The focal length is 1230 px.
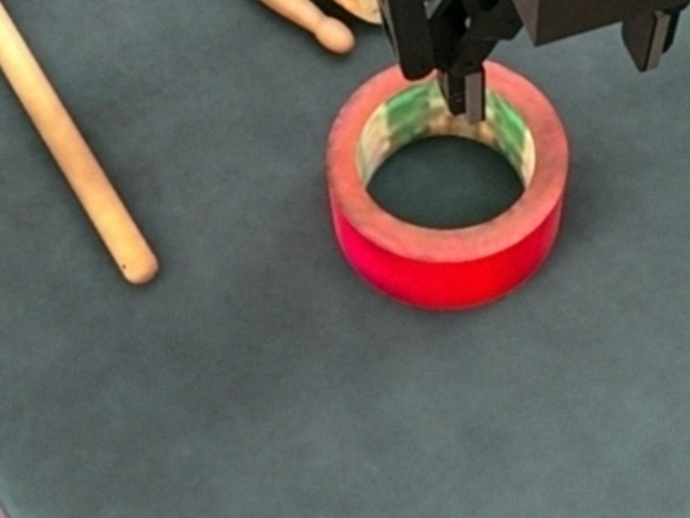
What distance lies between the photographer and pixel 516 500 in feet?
1.605

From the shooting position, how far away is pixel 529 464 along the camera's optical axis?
1.625 feet

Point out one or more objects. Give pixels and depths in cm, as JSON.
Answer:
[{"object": "red tape roll", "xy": [392, 123], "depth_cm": 54.5}]

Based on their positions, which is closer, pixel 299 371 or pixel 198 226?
pixel 299 371

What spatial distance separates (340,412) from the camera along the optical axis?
1.682ft

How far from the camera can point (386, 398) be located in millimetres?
513

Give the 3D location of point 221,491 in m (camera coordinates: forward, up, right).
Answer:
(0.502, -0.093, -0.049)

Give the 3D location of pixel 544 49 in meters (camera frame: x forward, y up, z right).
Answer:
(0.585, 0.101, 0.097)

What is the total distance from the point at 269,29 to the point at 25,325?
0.184m

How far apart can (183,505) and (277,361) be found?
0.228ft

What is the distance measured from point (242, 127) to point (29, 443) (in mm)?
171

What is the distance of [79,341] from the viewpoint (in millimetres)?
538

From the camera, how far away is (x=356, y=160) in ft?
1.693

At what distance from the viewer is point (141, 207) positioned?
56.5 cm

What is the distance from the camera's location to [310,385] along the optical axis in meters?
0.519

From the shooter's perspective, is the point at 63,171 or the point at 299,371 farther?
the point at 63,171

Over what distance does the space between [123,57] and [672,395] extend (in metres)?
0.306
